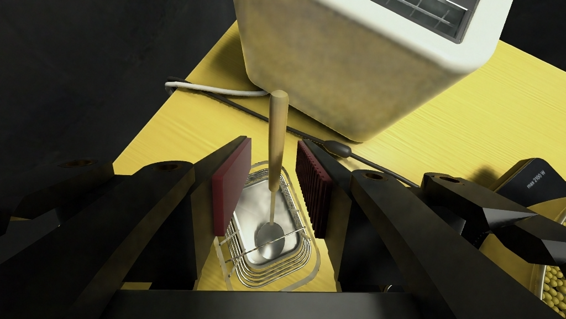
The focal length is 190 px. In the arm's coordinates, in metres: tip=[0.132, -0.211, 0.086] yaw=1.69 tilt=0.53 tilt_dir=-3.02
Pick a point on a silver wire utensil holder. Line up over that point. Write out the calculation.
Silver wire utensil holder: pixel (249, 220)
Spot straight below the gripper: (273, 163)
Gap right in the picture: about -0.026 m
Gap up in the picture: about -0.051 m
Picture right, in the arm's axes = (cos(yaw), sin(yaw)) = (cos(1.69), sin(1.69)) = (-0.119, 0.993)
Picture up, in the arm's axes = (-sin(yaw), cos(yaw)) = (-0.993, -0.119)
Move = gap right * picture right + gap up * picture up = -0.026 * (-0.119, 0.993) + (-0.051) * (-0.993, -0.119) = (0.054, -0.020) m
New position = tip + move = (0.132, -0.211) + (0.054, -0.020) = (0.186, -0.231) m
Distance to move = sqrt(0.054^2 + (-0.020)^2) = 0.058 m
Lined up already (within 0.02 m)? 0.058 >= 0.02, so no
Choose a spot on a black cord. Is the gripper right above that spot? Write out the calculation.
Black cord: pixel (333, 148)
Spot straight below the gripper: (273, 163)
Gap right in the picture: about 0.078 m
Gap up in the picture: about 0.044 m
Picture right, in the arm's axes = (cos(yaw), sin(yaw)) = (cos(1.69), sin(1.69)) = (-0.119, 0.993)
Picture up, in the arm's axes = (-sin(yaw), cos(yaw)) = (-0.993, -0.119)
Move = gap right * picture right + gap up * picture up = 0.078 * (-0.119, 0.993) + 0.044 * (-0.993, -0.119) = (-0.053, 0.072) m
New position = tip + move = (0.132, -0.211) + (-0.053, 0.072) = (0.079, -0.139) m
Distance to move = sqrt((-0.053)^2 + 0.072^2) = 0.089 m
Lined up (within 0.02 m)? 0.089 >= 0.02, so no
